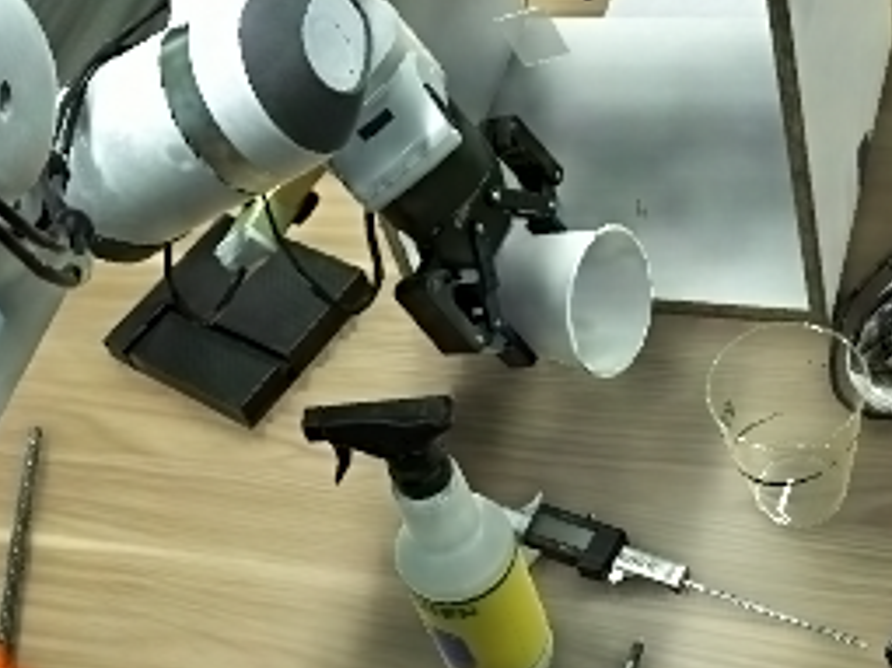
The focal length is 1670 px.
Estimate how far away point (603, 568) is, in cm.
103.3
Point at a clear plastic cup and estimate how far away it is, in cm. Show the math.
Position in the image: (795, 424)
Edges: (759, 509), (802, 322)
Apparent size = sqrt((802 - 759)^2 + (509 - 322)^2) = 192 px
True size: about 12.1 cm
Depth = focal length * true size / apparent size = 1670 * 12.1 / 192 = 105.2 cm
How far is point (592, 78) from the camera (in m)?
1.34
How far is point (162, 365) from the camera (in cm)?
124.2
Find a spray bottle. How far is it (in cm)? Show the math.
Position in the image: (498, 617)
Edges: (416, 605), (524, 561)
Apparent size = sqrt((524 - 416)^2 + (605 - 561)^2) = 117 px
True size: about 6.6 cm
Depth = focal length * true size / apparent size = 1670 * 6.6 / 117 = 94.2 cm
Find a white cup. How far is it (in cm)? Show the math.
Position in the image: (603, 313)
Edges: (567, 230), (583, 366)
Apparent size = sqrt((583 - 567)^2 + (366 - 230)^2) = 137 px
True size: about 8.2 cm
Depth = focal length * true size / apparent size = 1670 * 8.2 / 137 = 100.0 cm
